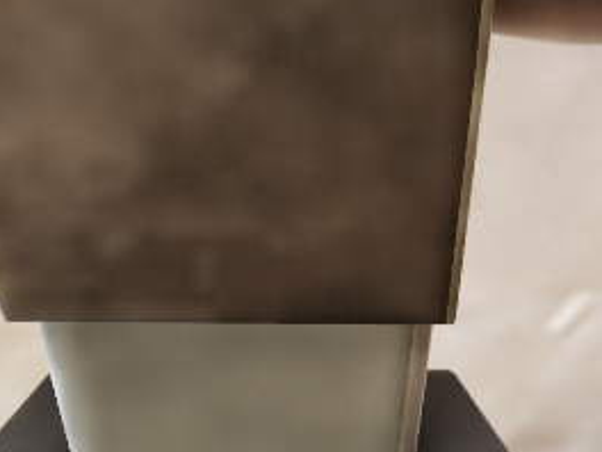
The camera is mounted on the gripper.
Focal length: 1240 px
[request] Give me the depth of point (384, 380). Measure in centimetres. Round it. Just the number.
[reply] 9
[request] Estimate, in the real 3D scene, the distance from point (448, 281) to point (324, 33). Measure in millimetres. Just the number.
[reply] 20
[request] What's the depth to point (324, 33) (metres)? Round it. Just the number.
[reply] 0.07
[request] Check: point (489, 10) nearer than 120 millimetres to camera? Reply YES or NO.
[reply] YES
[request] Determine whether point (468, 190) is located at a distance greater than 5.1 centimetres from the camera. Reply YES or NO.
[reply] YES
